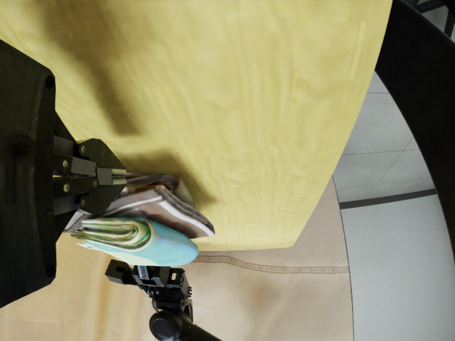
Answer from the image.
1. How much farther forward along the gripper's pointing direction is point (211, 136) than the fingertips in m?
0.027 m
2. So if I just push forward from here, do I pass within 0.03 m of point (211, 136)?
No
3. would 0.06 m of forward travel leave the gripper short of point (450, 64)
No
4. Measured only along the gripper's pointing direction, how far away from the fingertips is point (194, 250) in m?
0.110 m
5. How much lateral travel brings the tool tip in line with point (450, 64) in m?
0.378 m to the right
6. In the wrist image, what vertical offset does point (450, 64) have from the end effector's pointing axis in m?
0.143 m up
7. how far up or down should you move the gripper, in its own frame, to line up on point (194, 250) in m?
0.088 m down
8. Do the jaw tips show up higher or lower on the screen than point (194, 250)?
Higher
